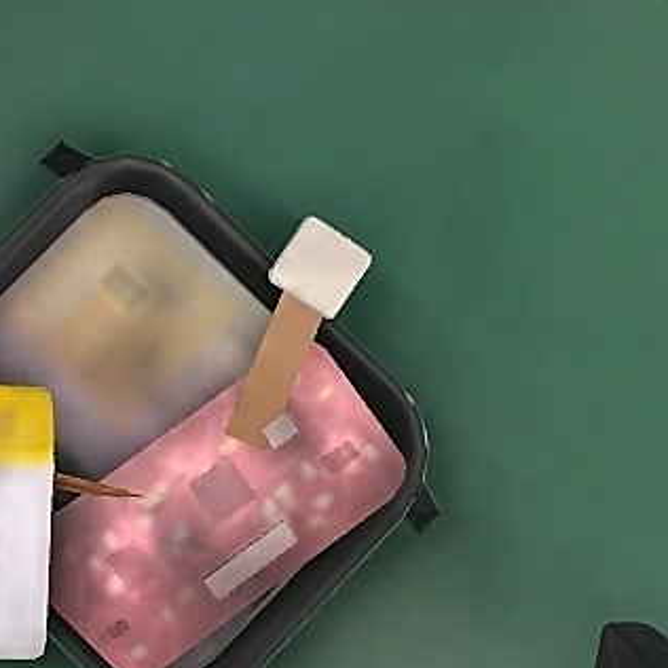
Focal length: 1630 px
what is distance of pixel <586, 421> to the camera
[m] Roughly is fine.
0.16 metres.
From the camera, how far is pixel <497, 576>? [m] Roughly is fine.
0.16 metres.
Along the viewing direction, how far away is pixel <275, 127>? [m] Roughly is fine.
0.15 metres.
